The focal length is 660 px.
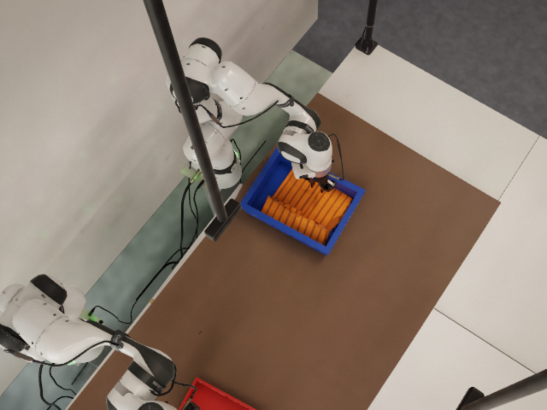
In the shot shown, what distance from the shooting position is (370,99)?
2.582 meters

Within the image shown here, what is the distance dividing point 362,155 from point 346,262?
43.1cm

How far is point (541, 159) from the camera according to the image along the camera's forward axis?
8.041ft

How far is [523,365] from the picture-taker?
216.0 centimetres

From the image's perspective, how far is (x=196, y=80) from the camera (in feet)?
6.328

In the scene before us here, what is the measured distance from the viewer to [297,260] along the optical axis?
2343 millimetres

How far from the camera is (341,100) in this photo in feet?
8.487

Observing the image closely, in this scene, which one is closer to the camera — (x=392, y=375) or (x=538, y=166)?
(x=392, y=375)

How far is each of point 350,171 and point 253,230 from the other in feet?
1.409

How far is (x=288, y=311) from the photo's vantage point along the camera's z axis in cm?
227.3

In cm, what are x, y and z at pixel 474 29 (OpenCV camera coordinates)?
(109.5, -95.6, 358.1)

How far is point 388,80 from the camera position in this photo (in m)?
2.611

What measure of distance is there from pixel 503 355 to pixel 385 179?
738 millimetres

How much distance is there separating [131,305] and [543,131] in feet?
7.245

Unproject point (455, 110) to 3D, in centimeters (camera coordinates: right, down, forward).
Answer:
(70.3, -36.5, 254.6)

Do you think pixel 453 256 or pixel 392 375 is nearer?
pixel 392 375

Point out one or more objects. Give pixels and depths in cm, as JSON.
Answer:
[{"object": "tub", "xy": [256, 198], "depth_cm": 243.6}]
